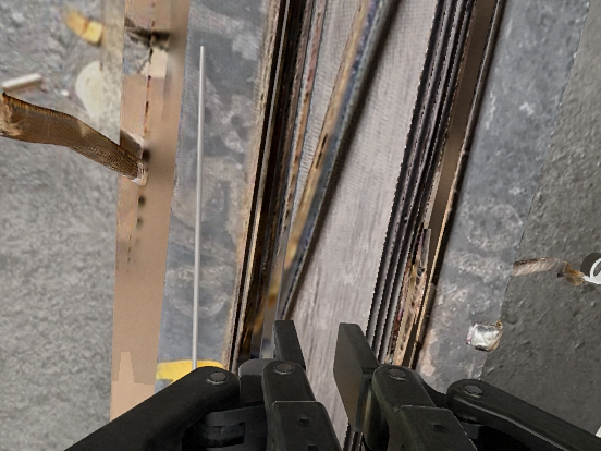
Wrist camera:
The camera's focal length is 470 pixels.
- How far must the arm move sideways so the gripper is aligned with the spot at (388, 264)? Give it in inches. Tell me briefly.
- For the spot at (388, 264): 1.9 in to the right.
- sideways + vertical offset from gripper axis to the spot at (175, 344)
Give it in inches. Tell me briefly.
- Shift 2.5 in to the left and 1.4 in down.
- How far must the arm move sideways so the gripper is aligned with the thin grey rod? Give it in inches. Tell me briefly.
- For the thin grey rod: 1.7 in to the left.
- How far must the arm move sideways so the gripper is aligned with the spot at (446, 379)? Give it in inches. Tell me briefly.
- For the spot at (446, 379): 3.5 in to the right.
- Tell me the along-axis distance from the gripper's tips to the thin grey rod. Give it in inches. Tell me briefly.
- About 3.0 in, forward only.
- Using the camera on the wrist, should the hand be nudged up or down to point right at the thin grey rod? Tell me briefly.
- Looks like up.
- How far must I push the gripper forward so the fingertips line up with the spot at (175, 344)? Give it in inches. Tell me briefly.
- 3.0 in from the fingertips.
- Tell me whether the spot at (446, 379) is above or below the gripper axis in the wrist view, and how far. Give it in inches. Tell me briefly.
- Should be 2.2 in down.
